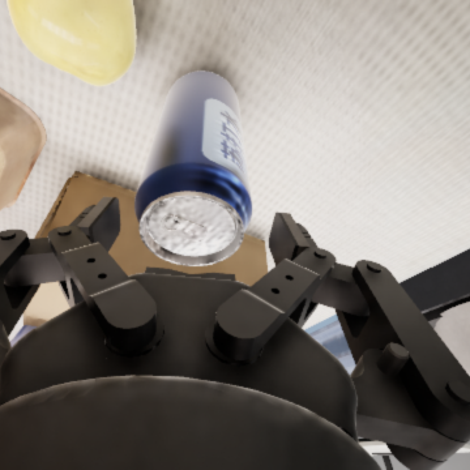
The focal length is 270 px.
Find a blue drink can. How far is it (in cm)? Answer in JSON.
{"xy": [208, 165], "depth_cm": 12.7}
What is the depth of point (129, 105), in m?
0.246
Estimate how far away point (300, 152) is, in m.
0.273
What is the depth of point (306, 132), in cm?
25.8
